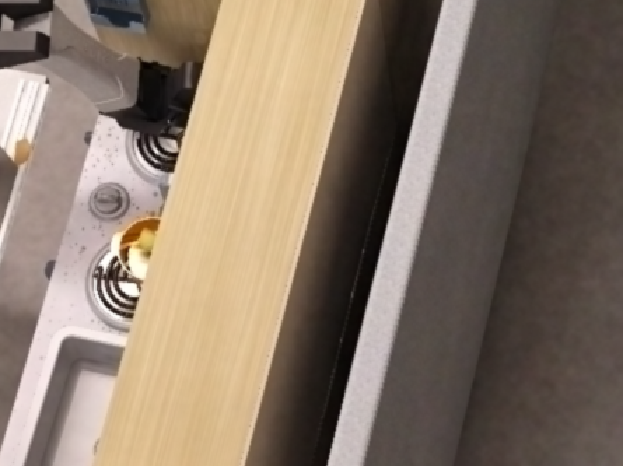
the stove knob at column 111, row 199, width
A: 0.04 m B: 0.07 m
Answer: A
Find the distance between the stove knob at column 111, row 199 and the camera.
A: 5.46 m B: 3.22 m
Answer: B
